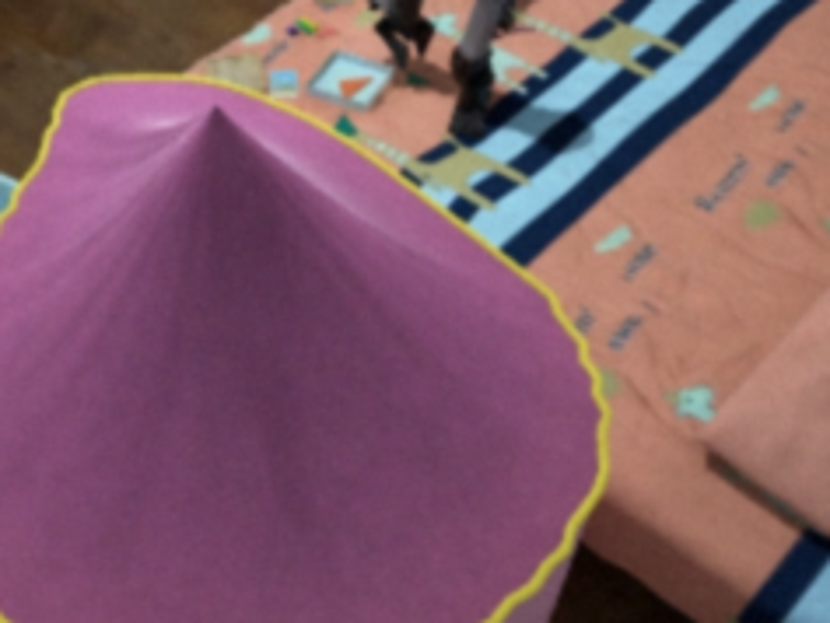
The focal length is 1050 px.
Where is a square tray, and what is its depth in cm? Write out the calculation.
Pixel: (337, 68)
Endpoints: (317, 70), (381, 91)
Size in pixels = √((381 − 317)² + (91 − 70)²) = 67 px
True size ≈ 17.2 cm
Distance = focal length × true size / size in pixels = 1050 × 17.2 / 67 = 269.6 cm
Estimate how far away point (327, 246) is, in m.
1.38
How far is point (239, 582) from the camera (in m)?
1.38
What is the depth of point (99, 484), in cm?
142.0
